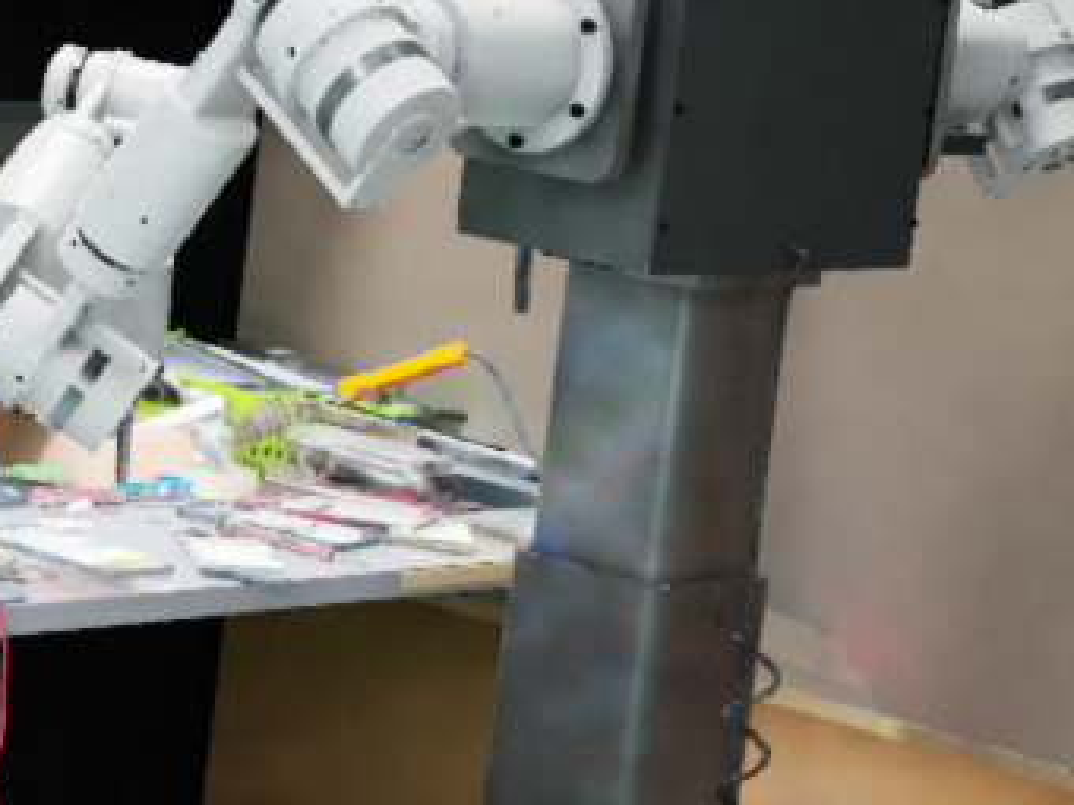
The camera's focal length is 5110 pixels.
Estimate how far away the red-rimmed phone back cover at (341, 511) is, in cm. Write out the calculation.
Physical size ≈ 16.8 cm
Edges: (240, 496), (435, 525)
Apparent size = √((435 - 240)² + (525 - 496)²) = 197 px
Depth = focal length · physical size / apparent size = 5110 · 16.8 / 197 = 435.8 cm
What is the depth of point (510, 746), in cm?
366.9
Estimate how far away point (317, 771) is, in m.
4.638
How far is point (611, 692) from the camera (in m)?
3.607
